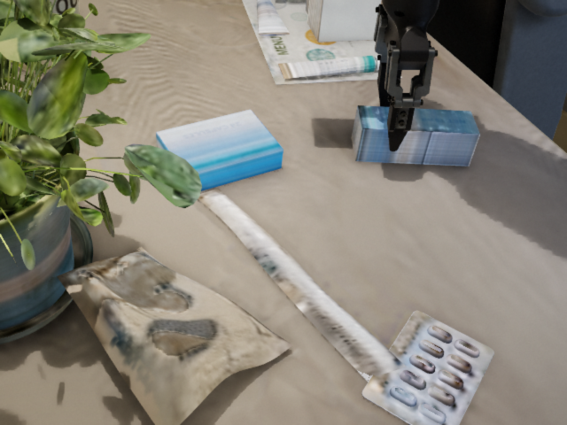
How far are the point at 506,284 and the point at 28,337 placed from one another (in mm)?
388

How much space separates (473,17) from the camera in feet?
2.904

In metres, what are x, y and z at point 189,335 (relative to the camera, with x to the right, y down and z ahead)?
(-0.065, 0.085, 0.476)

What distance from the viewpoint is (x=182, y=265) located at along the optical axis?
0.572 meters

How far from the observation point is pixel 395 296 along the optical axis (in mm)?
568

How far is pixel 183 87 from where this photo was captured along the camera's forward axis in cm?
76.2

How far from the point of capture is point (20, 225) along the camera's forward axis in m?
0.431

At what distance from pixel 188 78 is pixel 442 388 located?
45.0 centimetres

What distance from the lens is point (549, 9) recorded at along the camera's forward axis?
31.19 inches

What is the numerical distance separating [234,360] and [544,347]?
24.9 centimetres

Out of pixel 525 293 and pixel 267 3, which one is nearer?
pixel 525 293

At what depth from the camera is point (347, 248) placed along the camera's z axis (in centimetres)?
60.3

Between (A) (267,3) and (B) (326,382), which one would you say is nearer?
(B) (326,382)

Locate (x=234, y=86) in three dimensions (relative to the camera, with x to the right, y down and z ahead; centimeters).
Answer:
(-5.5, -14.2, 77.2)

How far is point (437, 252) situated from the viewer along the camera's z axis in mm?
609

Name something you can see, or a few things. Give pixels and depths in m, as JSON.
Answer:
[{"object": "plant pot saucer", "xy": [5, 335], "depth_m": 0.481}, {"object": "straw", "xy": [270, 255], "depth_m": 0.582}, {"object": "silver blister pack", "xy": [431, 397], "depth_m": 0.498}, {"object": "beige crumpled packet", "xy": [166, 368], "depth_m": 0.448}, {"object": "green potted plant", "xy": [27, 33], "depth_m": 0.395}, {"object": "white tube", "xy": [303, 71], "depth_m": 0.791}]

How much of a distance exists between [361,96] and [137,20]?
30.3 cm

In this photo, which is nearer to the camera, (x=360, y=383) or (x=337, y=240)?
(x=360, y=383)
